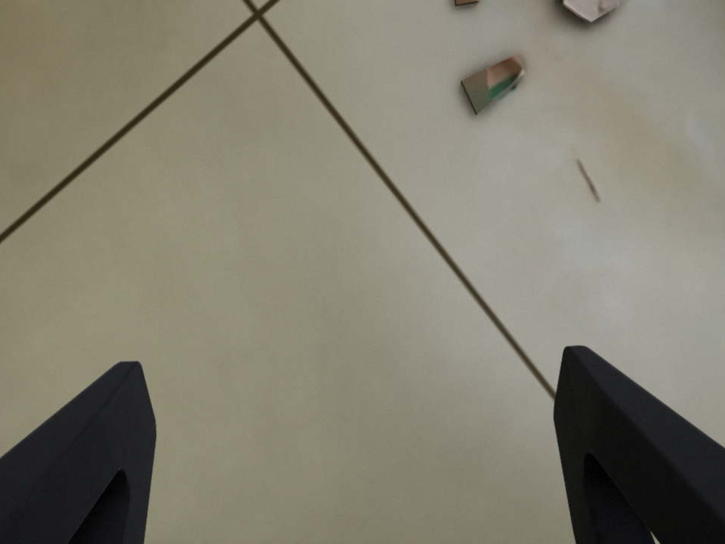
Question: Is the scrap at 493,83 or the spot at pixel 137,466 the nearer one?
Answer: spot at pixel 137,466

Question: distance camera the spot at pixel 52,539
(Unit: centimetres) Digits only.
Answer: 7.8

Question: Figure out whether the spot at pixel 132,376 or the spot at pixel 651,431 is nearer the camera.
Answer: spot at pixel 651,431

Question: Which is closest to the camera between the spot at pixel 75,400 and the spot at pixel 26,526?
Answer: spot at pixel 26,526

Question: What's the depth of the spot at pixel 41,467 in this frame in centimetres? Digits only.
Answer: 7.8

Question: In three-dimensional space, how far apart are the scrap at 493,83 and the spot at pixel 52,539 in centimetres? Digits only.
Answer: 42.6

